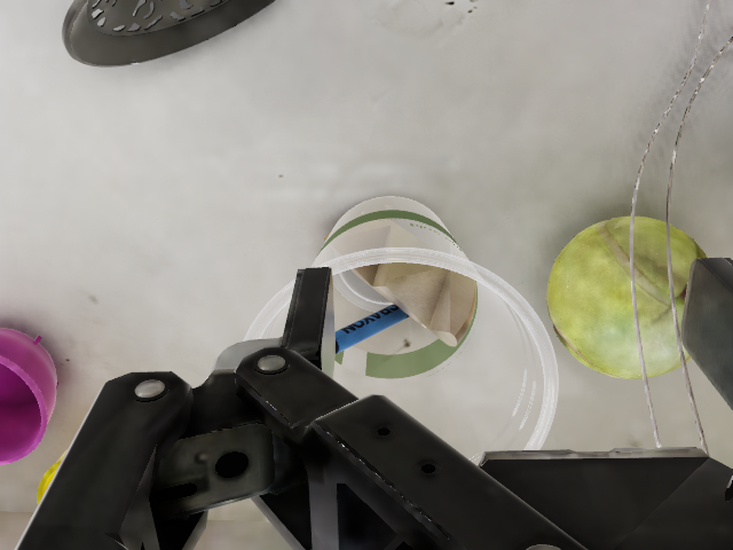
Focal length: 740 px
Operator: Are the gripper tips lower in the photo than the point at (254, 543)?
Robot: No
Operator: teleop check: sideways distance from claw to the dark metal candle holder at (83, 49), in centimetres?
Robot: Left by 11.9 centimeters
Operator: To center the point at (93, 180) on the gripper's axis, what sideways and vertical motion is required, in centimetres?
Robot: Left by 14.3 centimeters and down by 1.8 centimeters
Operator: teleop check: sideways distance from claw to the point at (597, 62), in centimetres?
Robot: Right by 5.6 centimeters
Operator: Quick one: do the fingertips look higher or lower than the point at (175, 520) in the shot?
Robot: Higher
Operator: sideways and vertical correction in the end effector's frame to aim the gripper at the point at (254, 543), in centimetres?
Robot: Left by 8.7 centimeters and down by 20.0 centimeters
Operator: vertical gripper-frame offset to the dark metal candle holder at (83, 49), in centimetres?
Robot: Up by 4.1 centimeters
